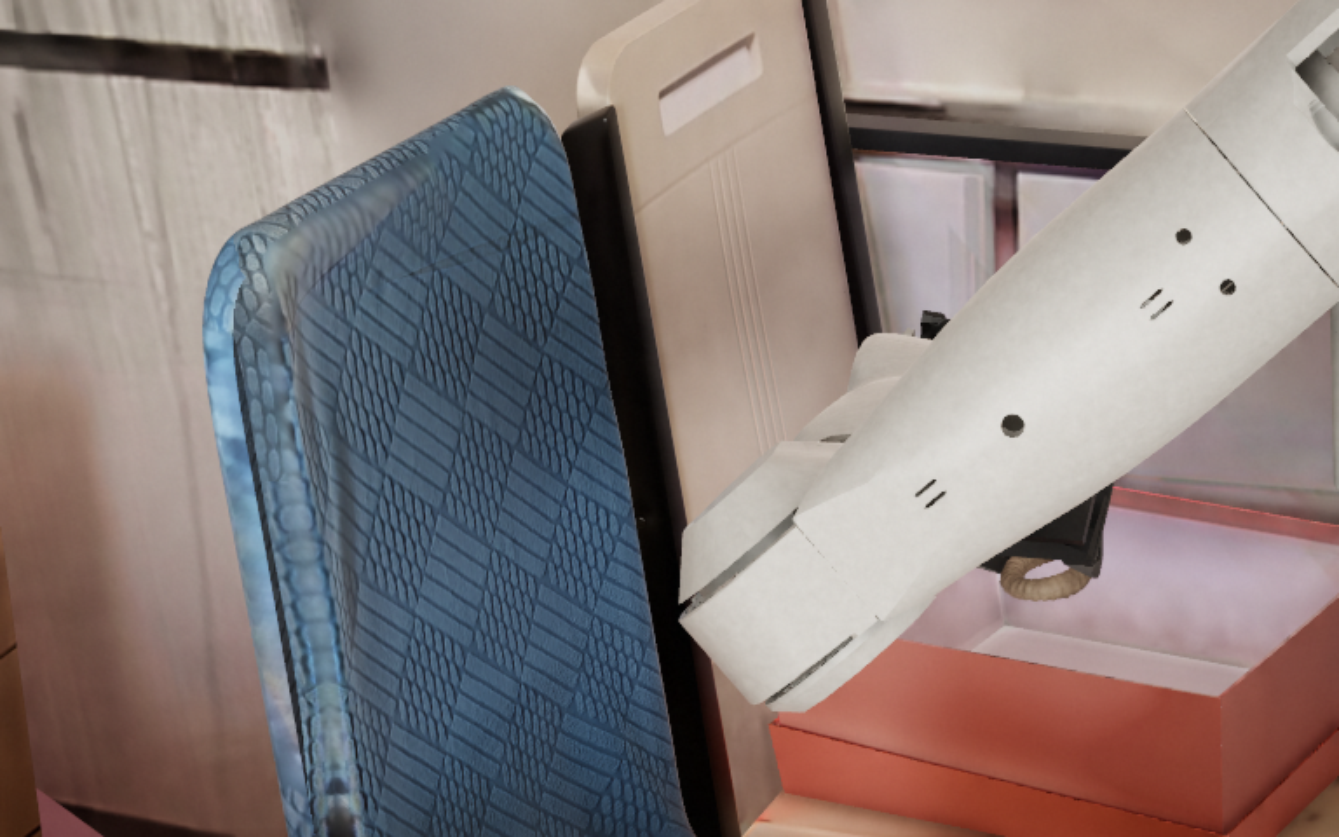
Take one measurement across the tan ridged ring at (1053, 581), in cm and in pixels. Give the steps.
Actual size ~ 5.3 cm
Edges: (1001, 575), (1085, 585)
Size in the image = sqrt((1085 - 1001)**2 + (585 - 575)**2) = 85 px
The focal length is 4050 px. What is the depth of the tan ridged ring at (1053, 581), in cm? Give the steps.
Depth = focal length * actual size / size in the image = 4050 * 5.3 / 85 = 252.5 cm
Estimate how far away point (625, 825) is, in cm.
247.3
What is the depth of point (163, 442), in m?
3.194
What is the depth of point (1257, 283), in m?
1.812
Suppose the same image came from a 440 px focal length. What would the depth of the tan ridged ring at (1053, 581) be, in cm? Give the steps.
Depth = focal length * actual size / size in the image = 440 * 5.3 / 85 = 27.4 cm
